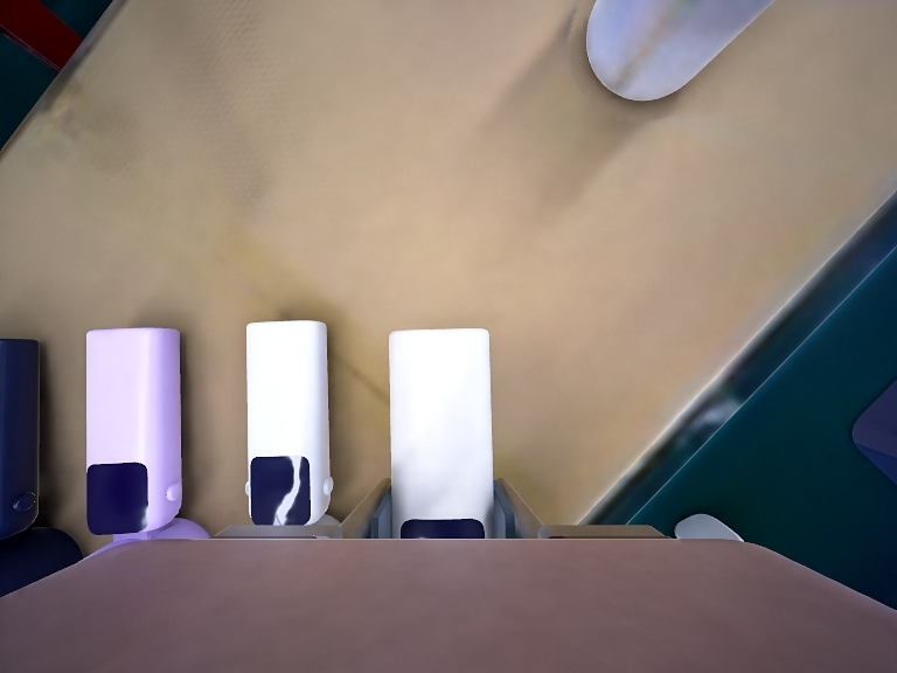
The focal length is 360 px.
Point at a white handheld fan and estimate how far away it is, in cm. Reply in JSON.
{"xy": [438, 455], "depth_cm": 12.7}
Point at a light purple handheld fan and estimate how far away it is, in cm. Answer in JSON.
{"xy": [119, 376], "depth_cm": 18.0}
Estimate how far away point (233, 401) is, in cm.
21.1
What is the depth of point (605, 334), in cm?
20.7
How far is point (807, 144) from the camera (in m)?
0.199
